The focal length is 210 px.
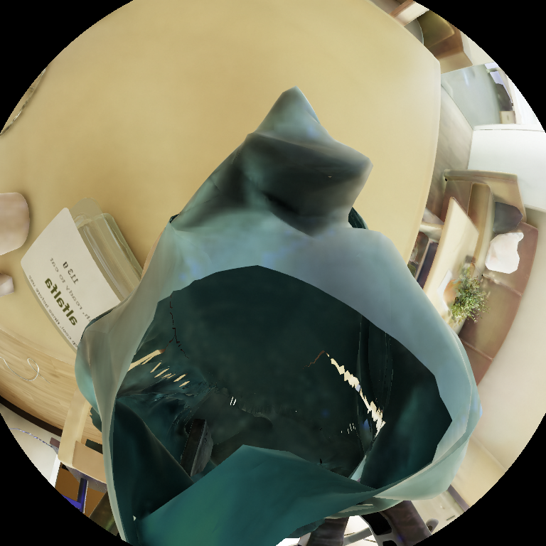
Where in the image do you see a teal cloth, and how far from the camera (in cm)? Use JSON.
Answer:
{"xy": [258, 272], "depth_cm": 16.3}

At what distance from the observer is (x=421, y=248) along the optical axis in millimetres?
1071

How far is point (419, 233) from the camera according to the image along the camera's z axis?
1078 millimetres

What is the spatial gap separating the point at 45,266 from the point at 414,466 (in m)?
0.241

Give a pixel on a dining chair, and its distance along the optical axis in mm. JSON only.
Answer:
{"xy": [76, 404], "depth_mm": 241}

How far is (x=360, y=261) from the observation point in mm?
25

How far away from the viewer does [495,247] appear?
0.939 metres

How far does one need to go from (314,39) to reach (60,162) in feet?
1.088

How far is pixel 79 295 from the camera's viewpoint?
12.4cm

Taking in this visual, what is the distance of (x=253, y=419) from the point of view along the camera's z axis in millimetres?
96

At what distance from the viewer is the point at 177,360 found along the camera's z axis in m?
0.076

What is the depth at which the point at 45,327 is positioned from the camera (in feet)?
0.536

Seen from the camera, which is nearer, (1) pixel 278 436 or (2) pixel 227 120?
(1) pixel 278 436

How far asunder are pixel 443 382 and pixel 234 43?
0.956 feet

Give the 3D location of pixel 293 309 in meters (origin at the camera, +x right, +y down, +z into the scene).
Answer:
(0.015, 0.026, 0.149)

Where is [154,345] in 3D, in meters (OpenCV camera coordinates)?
(-0.042, 0.025, 0.063)

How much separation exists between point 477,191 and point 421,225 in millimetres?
727

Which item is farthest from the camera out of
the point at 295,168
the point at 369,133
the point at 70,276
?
the point at 369,133

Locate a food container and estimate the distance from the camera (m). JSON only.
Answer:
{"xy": [116, 232], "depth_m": 0.159}

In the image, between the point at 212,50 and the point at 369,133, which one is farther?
the point at 369,133
